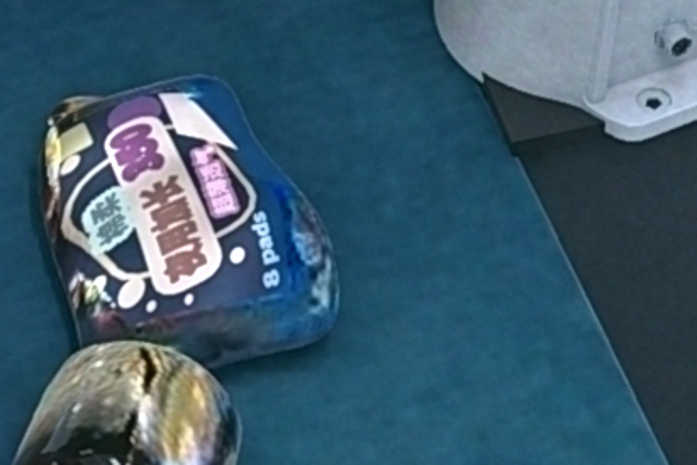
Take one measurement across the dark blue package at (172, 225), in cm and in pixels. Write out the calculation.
Actual size: about 11.7 cm
Edges: (52, 254), (303, 194)
Size in pixels = sqrt((303 - 52)^2 + (254 - 194)^2) = 258 px
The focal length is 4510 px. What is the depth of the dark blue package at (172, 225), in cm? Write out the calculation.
Distance from the camera = focal length * actual size / size in pixels = 4510 * 11.7 / 258 = 204.5 cm
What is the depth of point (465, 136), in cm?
214.4
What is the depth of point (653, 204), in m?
2.216
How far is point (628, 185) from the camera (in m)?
2.200
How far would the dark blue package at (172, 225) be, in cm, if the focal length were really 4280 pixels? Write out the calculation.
Distance from the camera = focal length * actual size / size in pixels = 4280 * 11.7 / 258 = 194.1 cm
